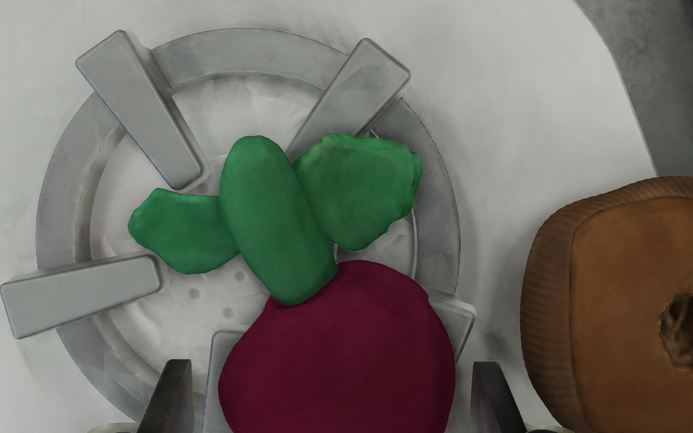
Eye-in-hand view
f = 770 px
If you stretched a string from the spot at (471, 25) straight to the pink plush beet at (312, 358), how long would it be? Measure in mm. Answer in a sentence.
Going straight from the spot at (471, 25) to the pink plush beet at (312, 358) covers 112 mm.
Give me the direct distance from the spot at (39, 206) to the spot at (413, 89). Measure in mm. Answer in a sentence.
As the crow flies, the spot at (39, 206) to the spot at (413, 89) is 121 mm.
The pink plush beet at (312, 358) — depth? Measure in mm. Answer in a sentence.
From the viewpoint of this photo, the pink plush beet at (312, 358) is 194 mm away.
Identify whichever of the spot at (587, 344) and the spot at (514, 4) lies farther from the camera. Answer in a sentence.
Of the spot at (587, 344) and the spot at (514, 4), the more distant from the viewpoint is the spot at (514, 4).
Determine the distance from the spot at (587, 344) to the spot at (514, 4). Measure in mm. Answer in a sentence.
The 3D distance between the spot at (587, 344) and the spot at (514, 4) comes to 106 mm.
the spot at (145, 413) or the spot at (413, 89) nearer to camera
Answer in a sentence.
Of the spot at (145, 413) and the spot at (413, 89), the one in front from the camera's view is the spot at (145, 413).
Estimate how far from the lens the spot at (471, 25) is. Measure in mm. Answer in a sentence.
In camera coordinates, the spot at (471, 25) has a depth of 235 mm.
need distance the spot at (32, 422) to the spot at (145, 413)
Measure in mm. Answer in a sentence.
The distance from the spot at (32, 422) to the spot at (145, 413) is 99 mm.
